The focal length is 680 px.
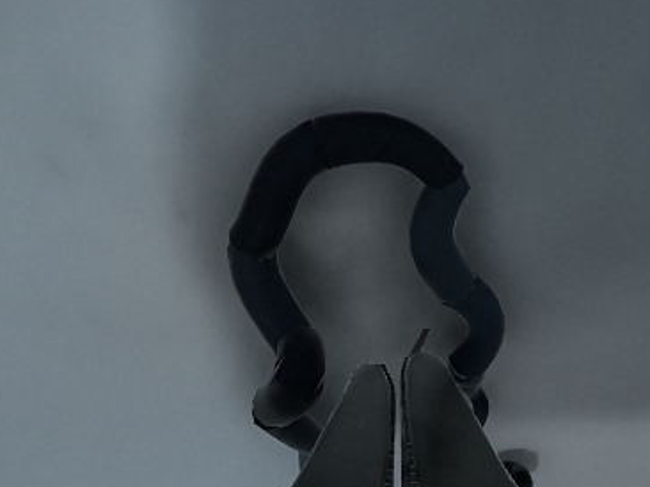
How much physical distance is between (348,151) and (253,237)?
0.56 inches

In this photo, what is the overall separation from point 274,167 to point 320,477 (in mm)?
34

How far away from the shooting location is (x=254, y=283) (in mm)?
80

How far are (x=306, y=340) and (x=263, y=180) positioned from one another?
1.9 centimetres

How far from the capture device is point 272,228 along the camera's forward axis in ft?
0.247

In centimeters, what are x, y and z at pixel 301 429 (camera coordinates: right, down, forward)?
(-0.3, 2.5, 8.9)

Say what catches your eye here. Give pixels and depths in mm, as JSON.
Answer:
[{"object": "black cord bracelet", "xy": [302, 391], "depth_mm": 74}]

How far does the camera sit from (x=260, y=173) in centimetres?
7.5

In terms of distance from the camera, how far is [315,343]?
0.258 feet

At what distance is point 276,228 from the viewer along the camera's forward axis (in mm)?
76

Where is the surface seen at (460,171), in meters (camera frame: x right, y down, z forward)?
(0.015, -0.008, 0.073)

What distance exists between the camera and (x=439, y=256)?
75 mm

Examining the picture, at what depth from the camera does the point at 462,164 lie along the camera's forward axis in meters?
0.073

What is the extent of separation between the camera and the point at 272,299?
0.080m

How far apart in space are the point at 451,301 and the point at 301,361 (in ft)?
0.063
